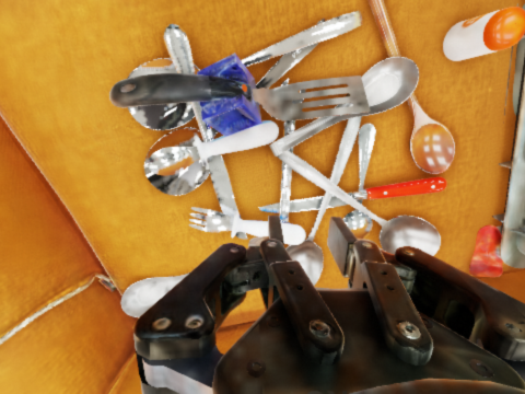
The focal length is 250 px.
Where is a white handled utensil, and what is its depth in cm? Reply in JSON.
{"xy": [168, 161], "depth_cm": 23.6}
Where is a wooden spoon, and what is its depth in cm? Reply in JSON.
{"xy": [435, 157], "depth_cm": 27.9}
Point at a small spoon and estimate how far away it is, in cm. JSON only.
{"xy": [365, 151], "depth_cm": 27.7}
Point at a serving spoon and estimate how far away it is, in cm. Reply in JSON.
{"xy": [404, 224], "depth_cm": 31.3}
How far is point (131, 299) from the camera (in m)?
0.336
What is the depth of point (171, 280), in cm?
33.9
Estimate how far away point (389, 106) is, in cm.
24.8
